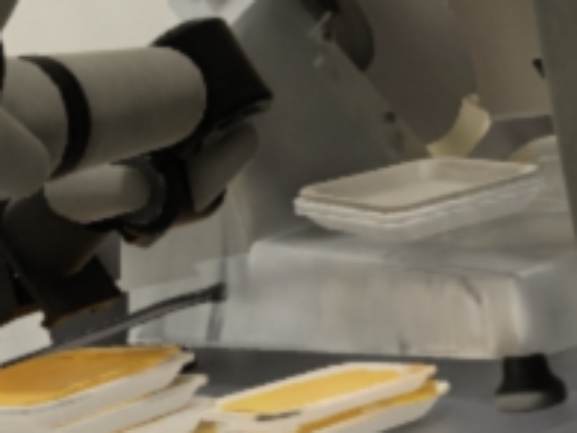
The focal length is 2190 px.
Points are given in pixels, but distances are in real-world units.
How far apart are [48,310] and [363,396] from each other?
0.643 feet

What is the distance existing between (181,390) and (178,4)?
42.7 cm

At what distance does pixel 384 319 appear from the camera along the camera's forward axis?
56.02 inches

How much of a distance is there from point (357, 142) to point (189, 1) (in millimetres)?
161

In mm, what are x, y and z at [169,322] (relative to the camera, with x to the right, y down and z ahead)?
(-90, 80, 1644)

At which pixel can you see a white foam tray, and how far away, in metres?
[519, 198], 1.480 metres

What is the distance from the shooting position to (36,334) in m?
1.788

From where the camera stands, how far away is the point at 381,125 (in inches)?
63.96

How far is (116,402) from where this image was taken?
1.253m

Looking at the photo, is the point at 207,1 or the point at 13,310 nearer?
the point at 13,310

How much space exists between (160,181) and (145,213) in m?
0.022

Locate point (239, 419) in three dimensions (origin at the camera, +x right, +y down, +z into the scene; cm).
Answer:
(-2.9, 12.2, 130.7)

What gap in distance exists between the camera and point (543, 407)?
4.281 ft

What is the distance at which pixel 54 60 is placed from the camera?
3.511 feet

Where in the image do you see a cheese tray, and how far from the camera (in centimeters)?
(175, 422), 126.8 centimeters

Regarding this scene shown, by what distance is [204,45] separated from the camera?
1.186 m

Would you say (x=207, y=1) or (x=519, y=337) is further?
(x=207, y=1)

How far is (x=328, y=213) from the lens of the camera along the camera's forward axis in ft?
4.903
